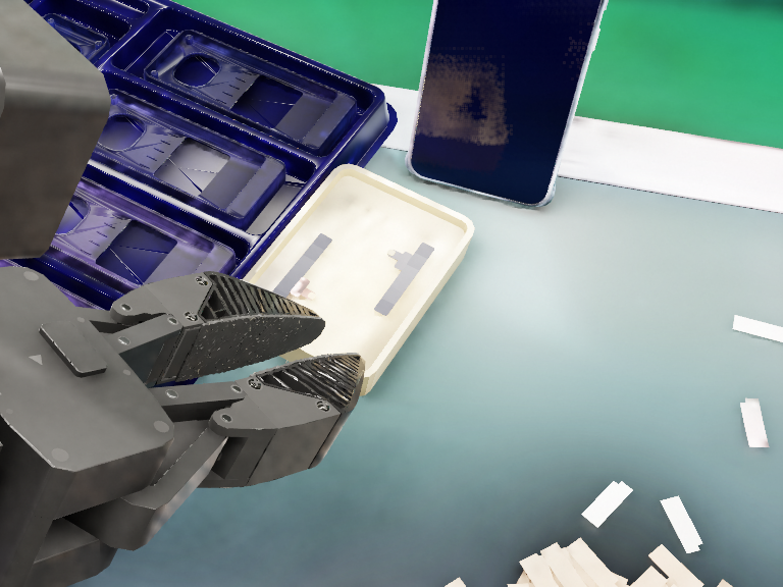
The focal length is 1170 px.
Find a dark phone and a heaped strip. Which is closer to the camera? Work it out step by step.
Dark phone: pixel (521, 121), depth ≈ 51.8 cm
Heaped strip: pixel (557, 556), depth ≈ 44.2 cm
Comparison: 44.2 < 51.8
Closer to the camera: heaped strip
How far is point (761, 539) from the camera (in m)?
0.450
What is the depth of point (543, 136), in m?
0.518
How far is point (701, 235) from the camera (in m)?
0.537
